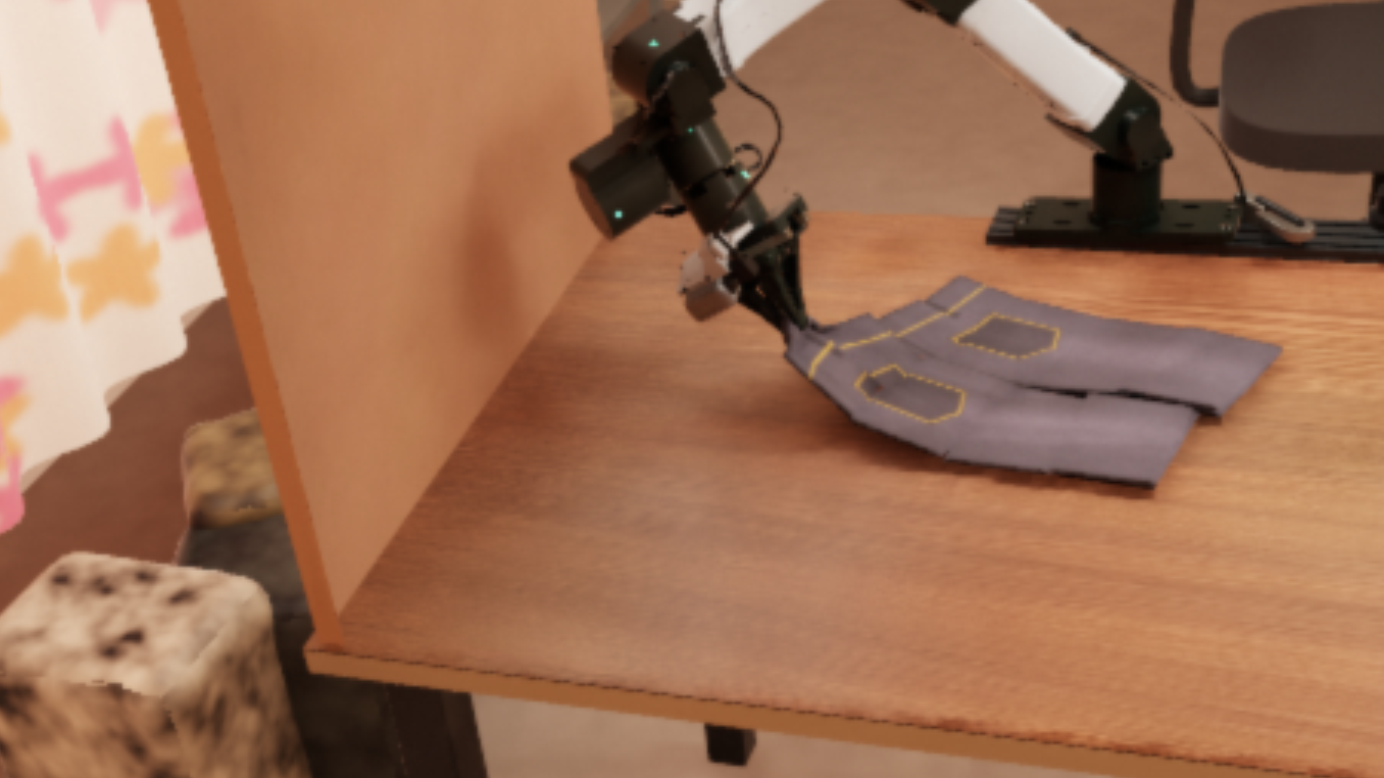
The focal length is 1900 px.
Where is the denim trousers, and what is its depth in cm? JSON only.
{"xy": [966, 390], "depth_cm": 162.0}
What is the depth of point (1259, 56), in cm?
269.1
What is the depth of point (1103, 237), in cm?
178.1
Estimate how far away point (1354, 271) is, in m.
1.697
